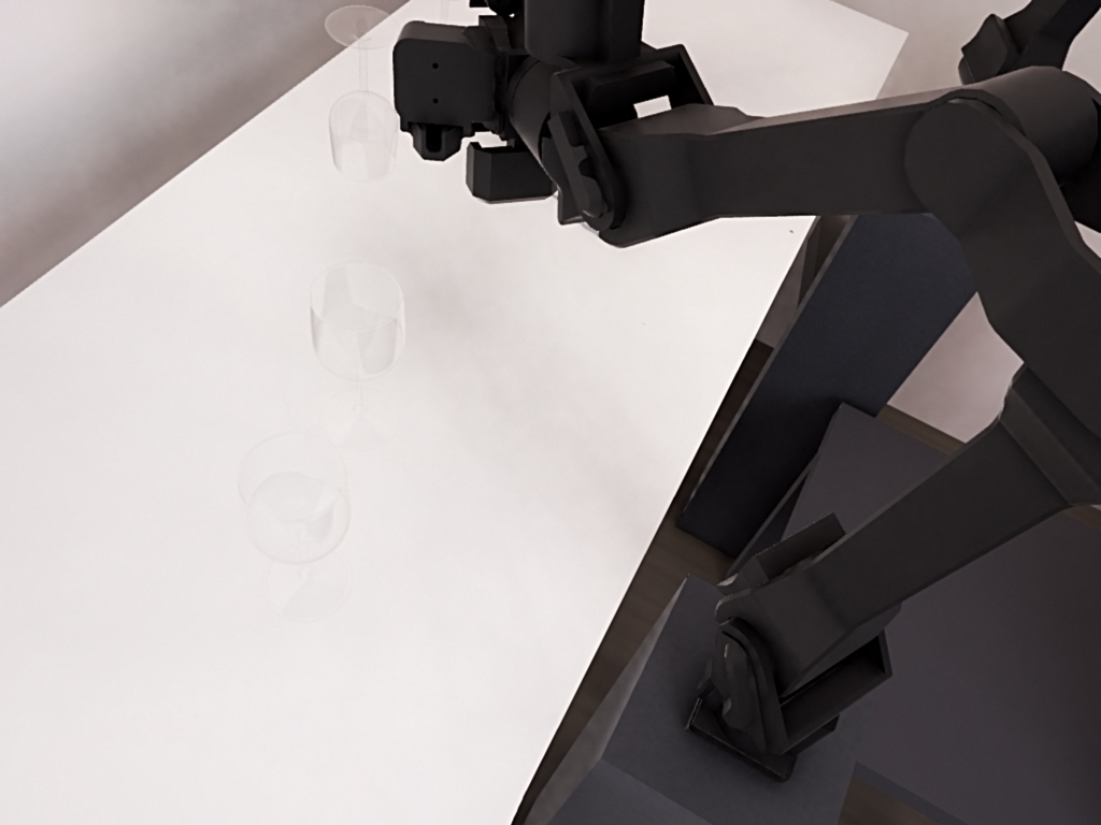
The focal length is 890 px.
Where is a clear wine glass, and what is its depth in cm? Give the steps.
Location: (354, 347)
Endpoints: (313, 356), (401, 356)
Apparent size = 401 - 313 = 88 px
Physical size ≈ 5.2 cm
Distance from the camera = focal length × physical size / apparent size = 890 × 5.2 / 88 = 52.6 cm
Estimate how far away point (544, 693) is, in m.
0.542
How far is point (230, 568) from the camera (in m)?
0.555
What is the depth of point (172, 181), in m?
0.735
